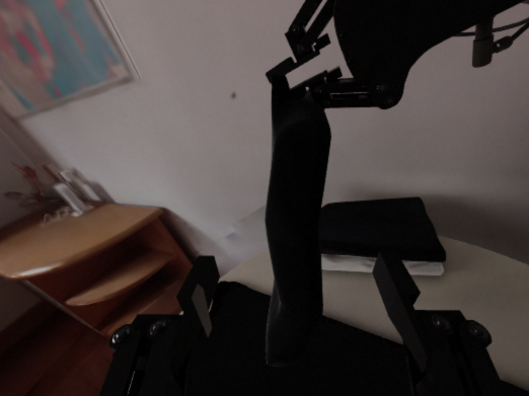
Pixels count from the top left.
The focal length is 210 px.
So if I just push forward from here, do I pass within 3.2 centimeters of point x=293, y=269? Format: JSON
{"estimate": false}

Is point x=368, y=53 on the gripper's line, within 5 centimeters? Format: JSON
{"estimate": false}

Could you work out how far sideways the hand needs to shift to line up with point x=486, y=46, in centimeters? Format: JSON Positive means left.
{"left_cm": -11.3}

